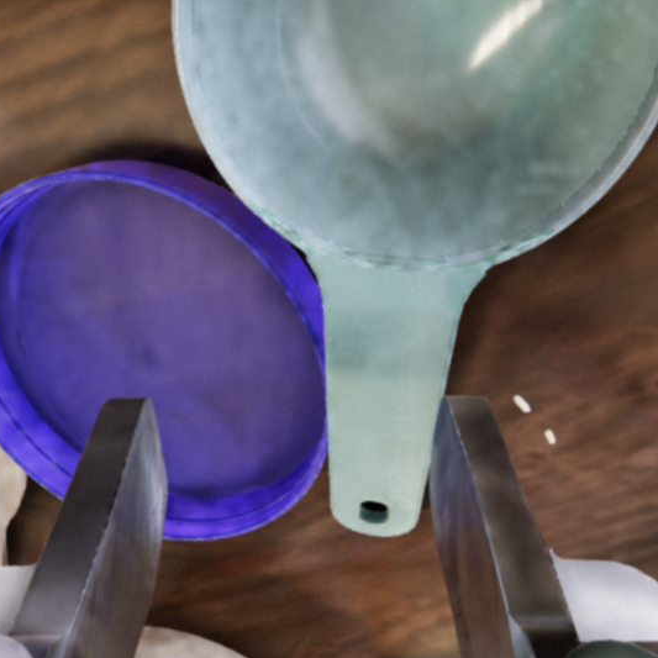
**Question:** Find the real distance, not the image one, between the point at (456, 233) and the point at (310, 421). (in centimetres) Just the number.
**Answer:** 6.5

**Question:** Find the real distance, not the image one, between the point at (233, 84) and the point at (385, 587). (in centimetres) Just the number.
**Answer:** 13.7

**Question:** Find the real distance, not the image one, between the point at (345, 21) and the point at (367, 154). (in centimetres) Just the number.
**Answer:** 2.2

